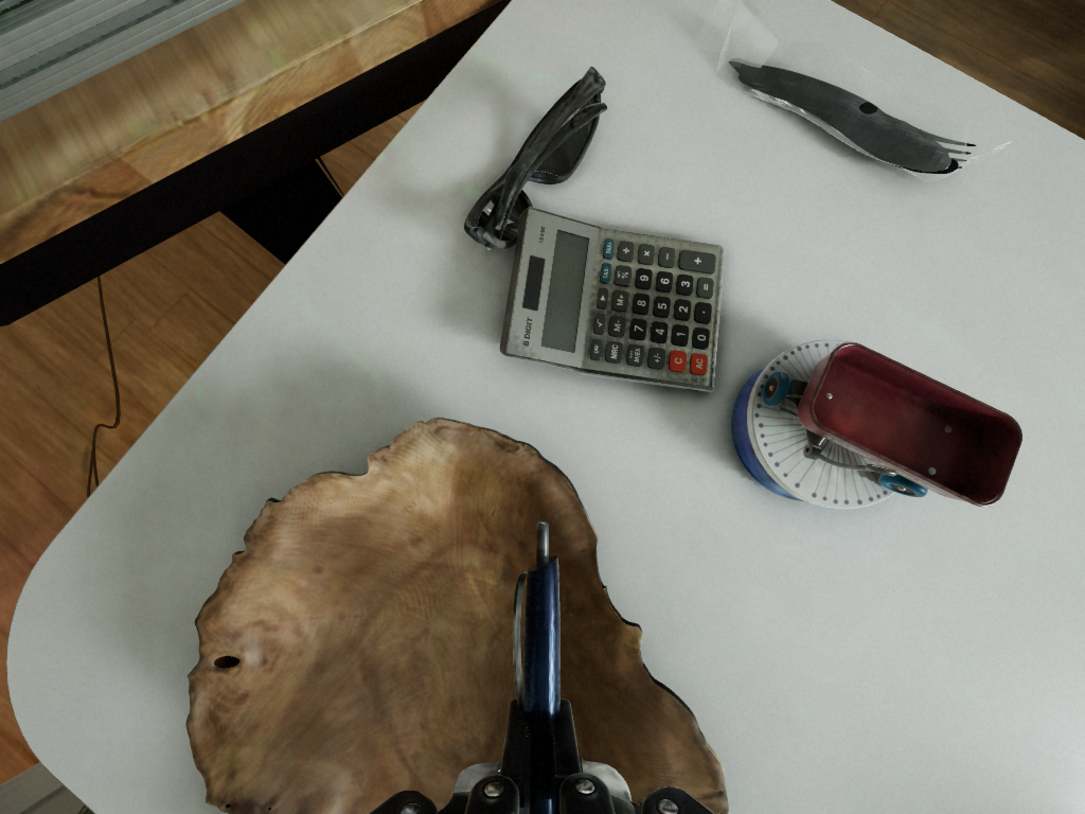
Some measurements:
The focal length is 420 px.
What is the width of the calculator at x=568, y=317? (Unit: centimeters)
14.2 cm

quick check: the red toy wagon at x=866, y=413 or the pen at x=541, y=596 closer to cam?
The pen

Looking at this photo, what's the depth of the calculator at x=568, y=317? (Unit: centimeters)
27.8 cm

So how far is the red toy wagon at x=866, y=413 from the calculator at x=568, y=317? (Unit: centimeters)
17.7 cm

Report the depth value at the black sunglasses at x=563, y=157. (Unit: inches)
12.2 in

